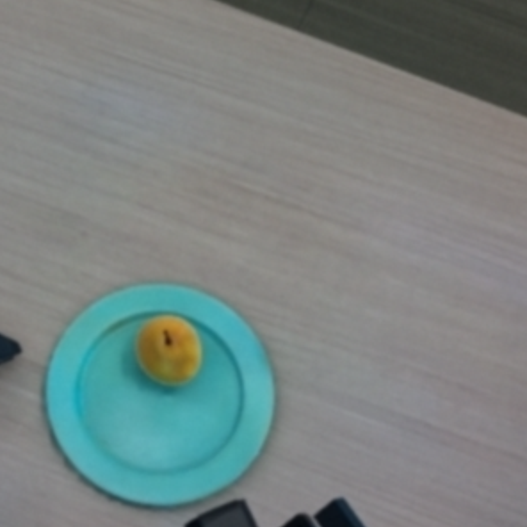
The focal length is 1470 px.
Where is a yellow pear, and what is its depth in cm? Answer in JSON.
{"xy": [155, 340], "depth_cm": 150.3}
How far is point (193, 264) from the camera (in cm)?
162.9
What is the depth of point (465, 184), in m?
1.660
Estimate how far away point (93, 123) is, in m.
1.711
